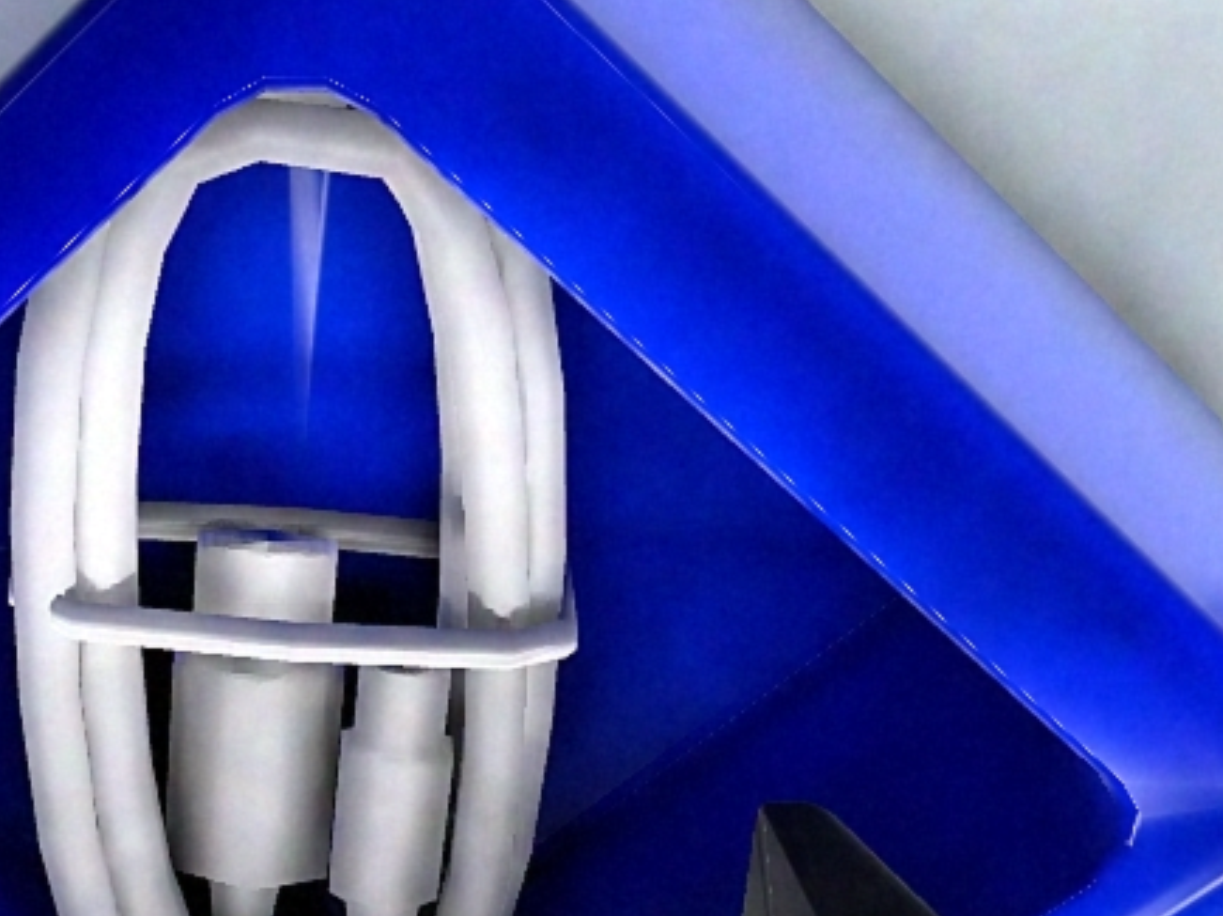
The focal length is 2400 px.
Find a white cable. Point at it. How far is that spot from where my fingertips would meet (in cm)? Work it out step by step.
Where the fingertips would meet: at (334, 889), depth ≈ 11.6 cm
White cable: at (421, 903), depth ≈ 14.9 cm
Forward = object depth − fingertip depth = 14.9 − 11.6 = 3.3 cm
Right of the fingertips ≈ 0.6 cm
Down from the fingertips ≈ 0.9 cm
Distance = √(forward² + right² + down²) = √(3.3² + 0.6² + 0.9²) = 3.5 cm
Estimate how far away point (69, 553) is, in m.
0.14
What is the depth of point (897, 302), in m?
0.11
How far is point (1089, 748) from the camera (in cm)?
11.9
